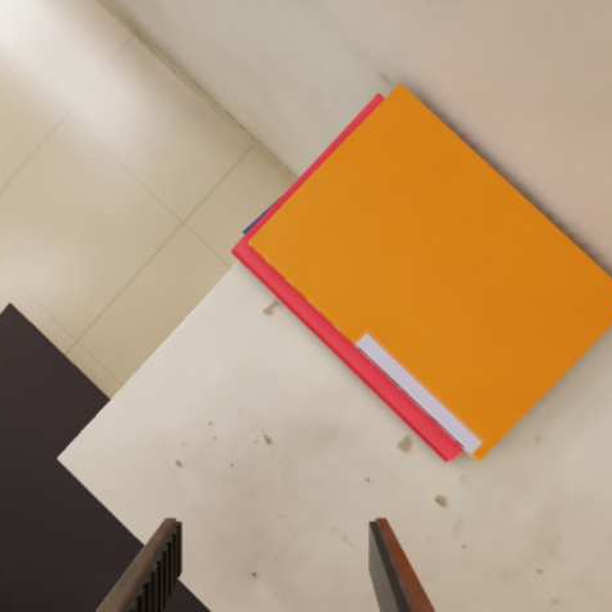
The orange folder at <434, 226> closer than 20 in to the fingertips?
Yes
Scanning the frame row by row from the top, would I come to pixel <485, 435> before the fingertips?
Yes
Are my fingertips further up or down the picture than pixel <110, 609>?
Up
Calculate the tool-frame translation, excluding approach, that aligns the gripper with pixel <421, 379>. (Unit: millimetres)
Right: 144 mm, up: 19 mm
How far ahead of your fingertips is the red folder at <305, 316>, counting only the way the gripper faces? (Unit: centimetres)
21.5 cm
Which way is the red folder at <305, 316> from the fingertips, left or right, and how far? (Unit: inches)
Right: 0.7 in
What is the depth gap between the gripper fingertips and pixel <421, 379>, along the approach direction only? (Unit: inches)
7.8 in
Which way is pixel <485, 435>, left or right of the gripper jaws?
Right
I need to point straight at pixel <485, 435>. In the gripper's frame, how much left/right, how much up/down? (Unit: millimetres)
Right: 212 mm, down: 41 mm
